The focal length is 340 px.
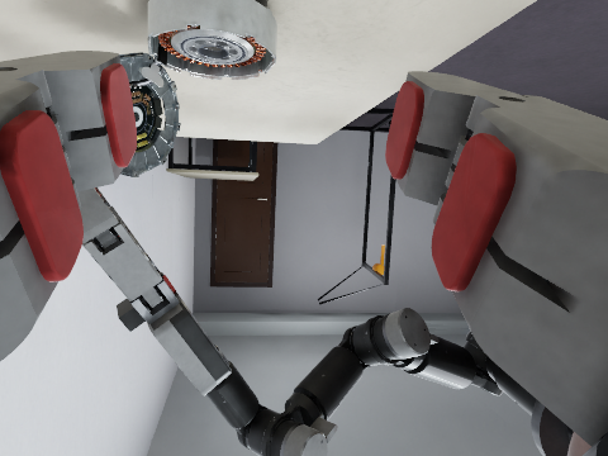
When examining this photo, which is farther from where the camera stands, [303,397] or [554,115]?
[303,397]

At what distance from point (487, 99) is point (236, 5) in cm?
18.6

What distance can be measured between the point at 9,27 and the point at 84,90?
0.289 metres

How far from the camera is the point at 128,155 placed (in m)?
0.115

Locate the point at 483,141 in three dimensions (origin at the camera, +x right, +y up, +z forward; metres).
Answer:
(0.033, 0.016, 0.068)

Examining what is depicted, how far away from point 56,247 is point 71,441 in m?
1.639

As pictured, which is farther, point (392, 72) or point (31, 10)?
point (392, 72)

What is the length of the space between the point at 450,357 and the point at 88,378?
141.7 cm

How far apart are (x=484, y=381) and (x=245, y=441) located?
1.526 feet

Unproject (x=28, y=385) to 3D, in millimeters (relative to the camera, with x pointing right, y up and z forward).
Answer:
(-816, -466, 946)

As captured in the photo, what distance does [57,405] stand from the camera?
1.114 metres

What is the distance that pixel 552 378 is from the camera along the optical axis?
0.057 metres

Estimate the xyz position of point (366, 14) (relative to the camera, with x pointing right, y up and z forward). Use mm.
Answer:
(44, 153, 249)

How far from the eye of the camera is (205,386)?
37.5 centimetres

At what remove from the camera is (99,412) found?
1479 millimetres

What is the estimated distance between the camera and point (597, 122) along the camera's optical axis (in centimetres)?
7.3

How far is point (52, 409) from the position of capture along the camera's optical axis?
1.083 meters

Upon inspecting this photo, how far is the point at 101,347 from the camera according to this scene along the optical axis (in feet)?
4.878

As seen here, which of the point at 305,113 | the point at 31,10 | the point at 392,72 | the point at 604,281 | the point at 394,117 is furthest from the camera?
the point at 305,113

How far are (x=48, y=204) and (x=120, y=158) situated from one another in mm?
52

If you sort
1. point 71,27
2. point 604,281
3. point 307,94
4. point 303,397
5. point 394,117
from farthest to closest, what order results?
point 303,397, point 307,94, point 71,27, point 394,117, point 604,281

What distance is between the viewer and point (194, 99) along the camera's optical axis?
18.81 inches

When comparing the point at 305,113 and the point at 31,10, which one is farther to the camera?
the point at 305,113
